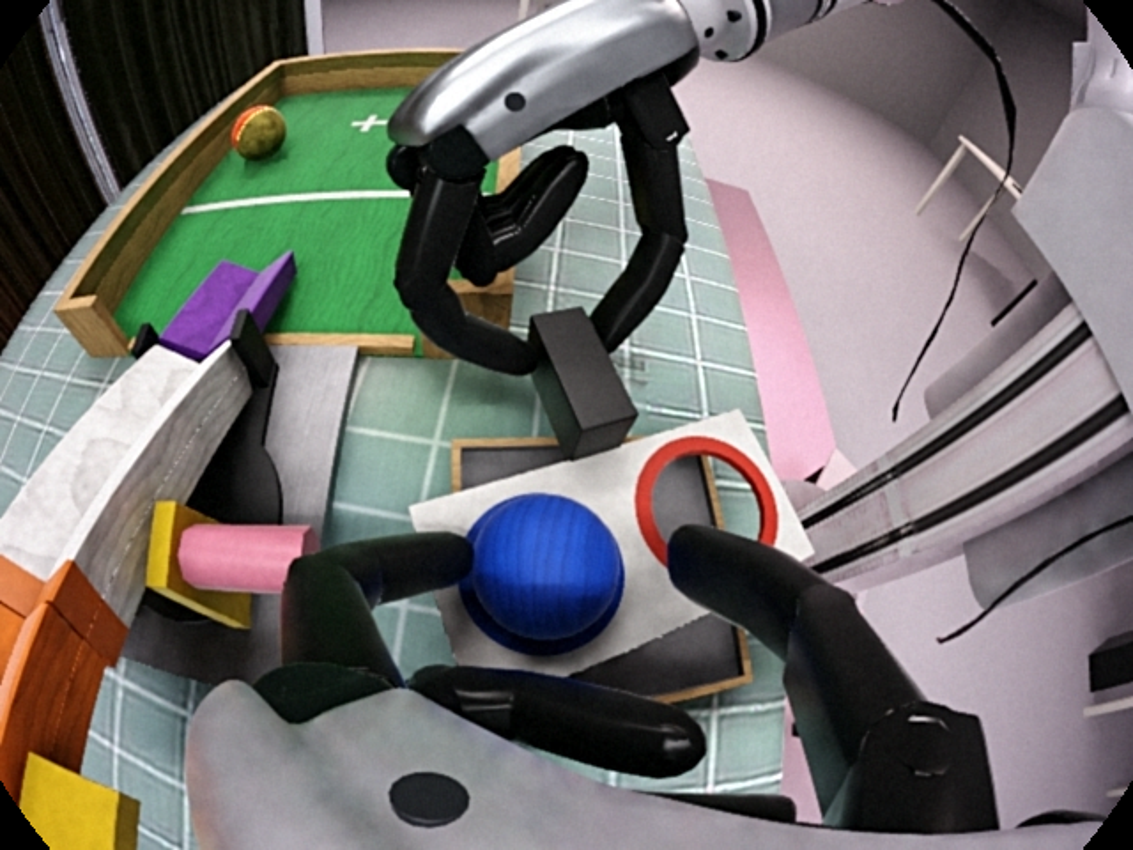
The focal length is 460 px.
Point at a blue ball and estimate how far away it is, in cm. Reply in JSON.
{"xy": [565, 549], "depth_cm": 10.9}
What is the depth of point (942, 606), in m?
0.992
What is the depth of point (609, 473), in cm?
15.2
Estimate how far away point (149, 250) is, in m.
0.237
